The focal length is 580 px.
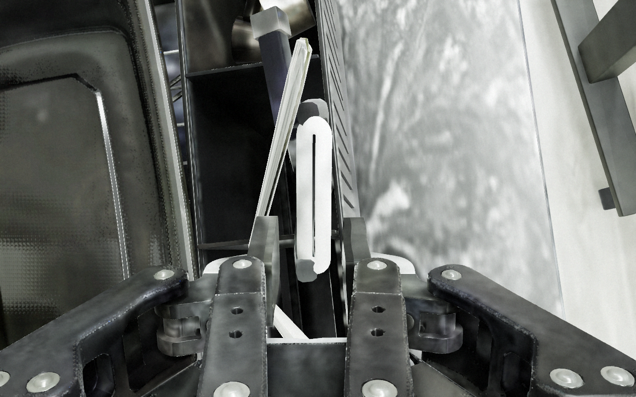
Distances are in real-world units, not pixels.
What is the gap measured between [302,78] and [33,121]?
0.174m

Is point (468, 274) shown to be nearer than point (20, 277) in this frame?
Yes

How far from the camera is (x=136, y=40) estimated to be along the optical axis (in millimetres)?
240

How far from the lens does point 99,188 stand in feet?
0.912

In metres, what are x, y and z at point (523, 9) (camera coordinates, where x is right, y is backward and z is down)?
(0.441, -1.250, -0.406)

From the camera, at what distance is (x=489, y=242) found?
1.219 feet

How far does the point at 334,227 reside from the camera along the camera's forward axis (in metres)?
0.371

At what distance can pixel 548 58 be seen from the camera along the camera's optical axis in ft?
4.049

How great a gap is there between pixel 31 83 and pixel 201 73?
0.104 m

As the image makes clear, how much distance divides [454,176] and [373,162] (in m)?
0.053

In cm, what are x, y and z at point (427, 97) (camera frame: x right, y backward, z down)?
(7.2, -38.5, -6.7)

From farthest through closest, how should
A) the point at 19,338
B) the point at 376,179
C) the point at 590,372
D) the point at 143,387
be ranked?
the point at 376,179, the point at 19,338, the point at 143,387, the point at 590,372

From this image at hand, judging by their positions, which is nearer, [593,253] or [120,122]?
[120,122]

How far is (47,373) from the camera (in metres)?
0.110

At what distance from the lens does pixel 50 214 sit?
0.914 ft

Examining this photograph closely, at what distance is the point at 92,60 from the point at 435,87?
0.699ft

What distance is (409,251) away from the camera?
0.378 metres

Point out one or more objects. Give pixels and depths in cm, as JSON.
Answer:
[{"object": "translucent utensil", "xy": [276, 158], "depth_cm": 19.3}]
